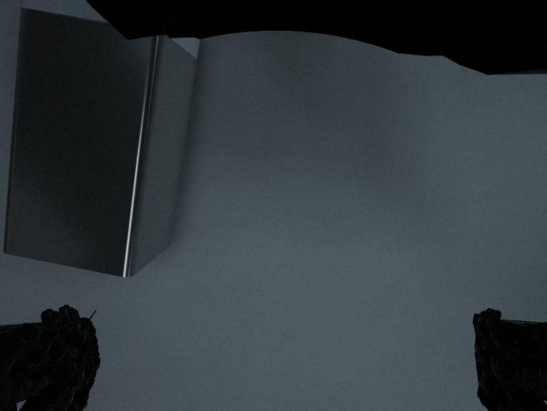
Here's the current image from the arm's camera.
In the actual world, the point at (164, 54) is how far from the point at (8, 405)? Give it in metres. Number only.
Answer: 0.135
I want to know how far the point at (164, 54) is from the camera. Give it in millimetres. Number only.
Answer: 166
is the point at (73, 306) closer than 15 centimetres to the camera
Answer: No.
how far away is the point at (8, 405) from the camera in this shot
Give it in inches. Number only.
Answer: 2.8
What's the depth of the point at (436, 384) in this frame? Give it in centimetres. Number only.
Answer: 23.9
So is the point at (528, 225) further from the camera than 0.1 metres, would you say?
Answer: Yes.
